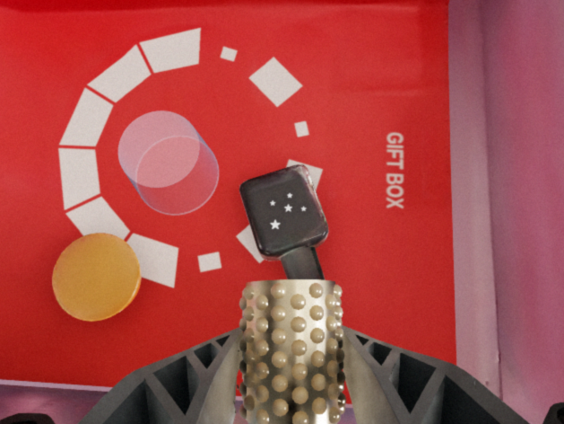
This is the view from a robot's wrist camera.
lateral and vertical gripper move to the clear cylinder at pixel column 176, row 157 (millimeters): 49 to the left; 38 up
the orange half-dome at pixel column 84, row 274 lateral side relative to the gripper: left
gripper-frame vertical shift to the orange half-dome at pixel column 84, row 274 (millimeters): 13 down
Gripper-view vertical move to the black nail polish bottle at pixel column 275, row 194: up
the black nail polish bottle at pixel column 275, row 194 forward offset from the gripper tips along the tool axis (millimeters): 93
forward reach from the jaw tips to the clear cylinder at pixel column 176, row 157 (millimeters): 87
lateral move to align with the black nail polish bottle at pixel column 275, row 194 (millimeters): 6 to the left
